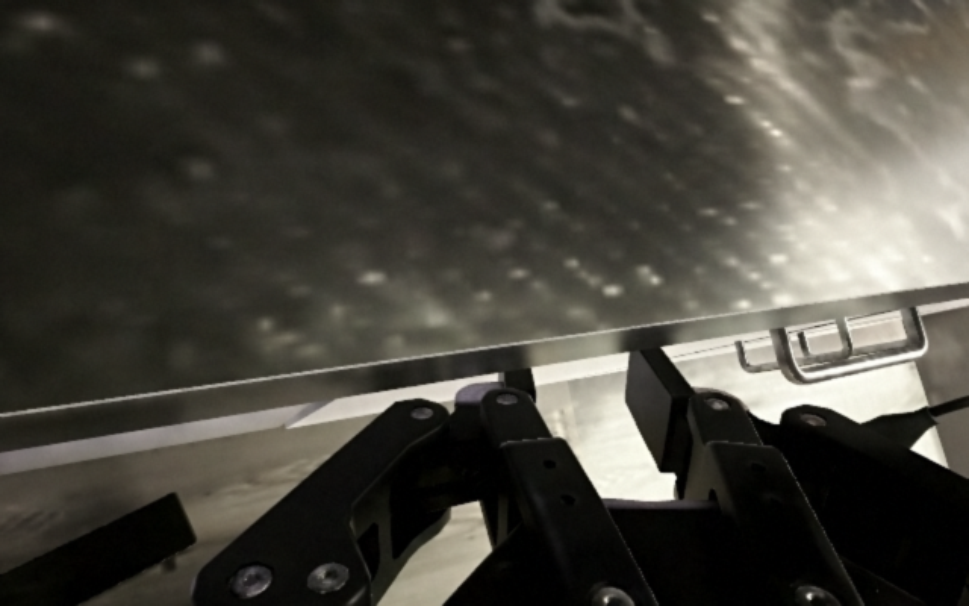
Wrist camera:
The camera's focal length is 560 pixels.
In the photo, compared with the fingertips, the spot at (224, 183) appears higher.
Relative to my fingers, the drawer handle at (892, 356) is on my right.
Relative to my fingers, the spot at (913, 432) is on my right.
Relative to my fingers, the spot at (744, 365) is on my right.
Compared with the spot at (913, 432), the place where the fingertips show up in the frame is higher.
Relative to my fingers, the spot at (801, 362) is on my right.
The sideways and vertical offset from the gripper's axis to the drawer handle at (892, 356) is 16.9 cm to the right and 3.9 cm down.
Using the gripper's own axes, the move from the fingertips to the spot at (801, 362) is 23.3 cm to the right, 12.3 cm down and 25.5 cm forward.
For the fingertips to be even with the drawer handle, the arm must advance 8.7 cm.
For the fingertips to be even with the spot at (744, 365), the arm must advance 30.2 cm.
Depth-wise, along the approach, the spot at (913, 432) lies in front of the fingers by 17.5 cm.
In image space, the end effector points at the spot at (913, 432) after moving down.
